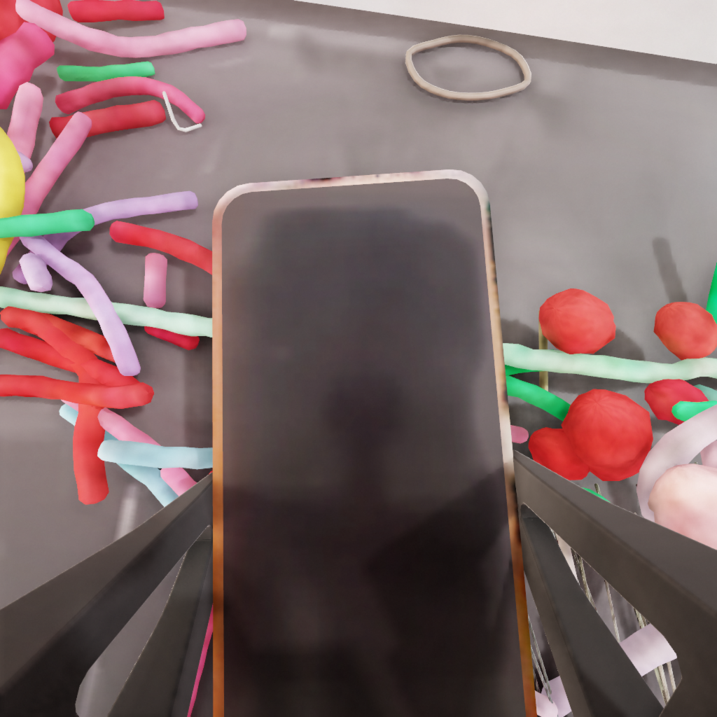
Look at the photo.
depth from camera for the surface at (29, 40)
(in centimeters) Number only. 13.8
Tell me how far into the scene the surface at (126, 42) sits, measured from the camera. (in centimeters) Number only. 15.6
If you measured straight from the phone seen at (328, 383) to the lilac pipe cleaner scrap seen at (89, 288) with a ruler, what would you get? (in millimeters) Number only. 89
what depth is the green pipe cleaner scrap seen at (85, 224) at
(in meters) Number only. 0.131
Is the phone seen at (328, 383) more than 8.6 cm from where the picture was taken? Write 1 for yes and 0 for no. 1
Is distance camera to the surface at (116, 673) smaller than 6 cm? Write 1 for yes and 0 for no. 0
